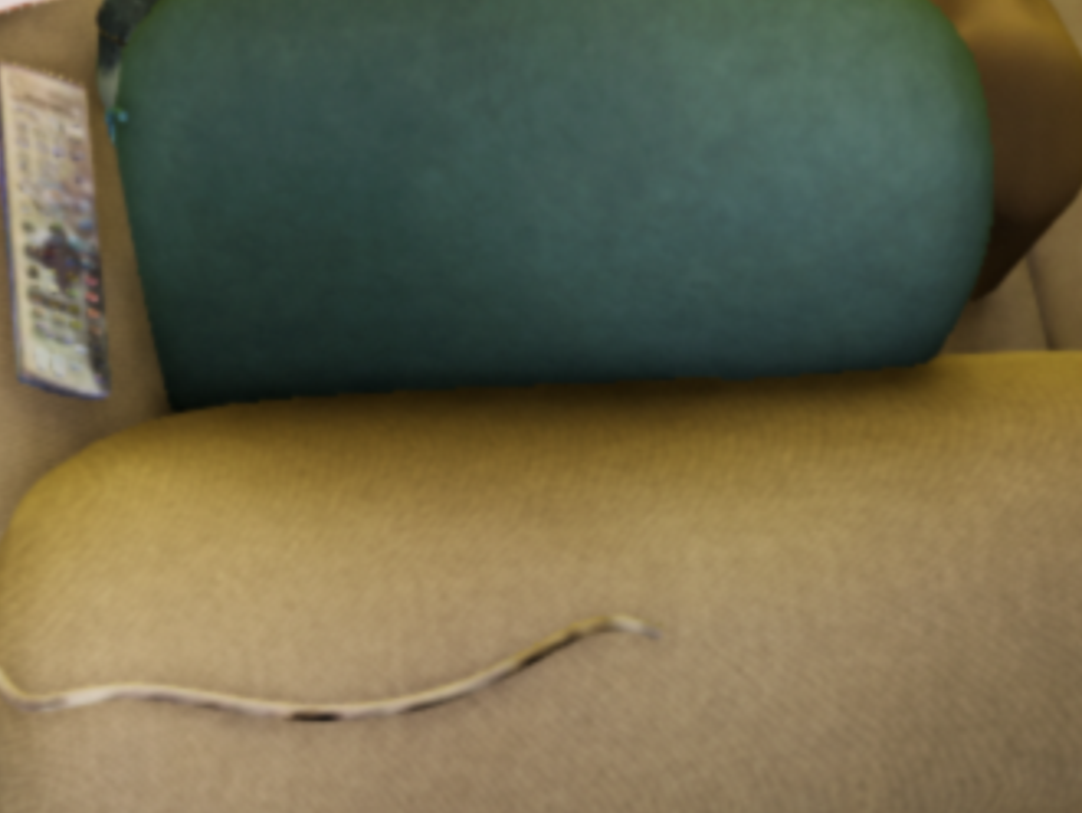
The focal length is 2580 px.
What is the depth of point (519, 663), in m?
1.10
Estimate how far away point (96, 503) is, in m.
1.13
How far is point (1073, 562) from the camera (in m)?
1.12
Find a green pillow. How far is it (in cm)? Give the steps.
Pixel: (316, 162)
Edges: (121, 181), (989, 131)
Size in the image = √((989 - 121)² + (181 - 131)²) = 869 px
Real size ≈ 40.8 cm
Depth = focal length × real size / size in the image = 2580 × 40.8 / 869 = 121.1 cm
